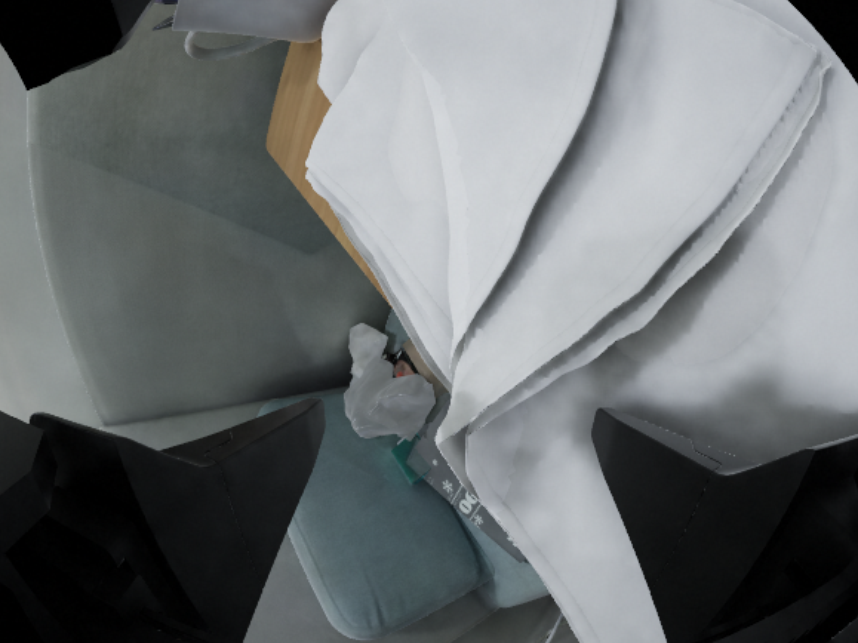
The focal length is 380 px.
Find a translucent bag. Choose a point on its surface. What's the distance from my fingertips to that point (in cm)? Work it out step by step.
Where the fingertips would meet: at (463, 423), depth: about 10.9 cm
Translucent bag: at (399, 408), depth: about 58.7 cm
Ahead = object depth - fingertip depth = 58.7 - 10.9 = 47.8 cm
Right of the fingertips: about -6.4 cm
Down from the fingertips: about 8.6 cm
Distance = sqrt(ahead^2 + right^2 + down^2) = sqrt(47.8^2 + (-6.4)^2 + 8.6^2) = 49.0 cm
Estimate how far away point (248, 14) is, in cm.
15.9
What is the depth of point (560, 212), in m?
0.11
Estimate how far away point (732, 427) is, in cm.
8.1
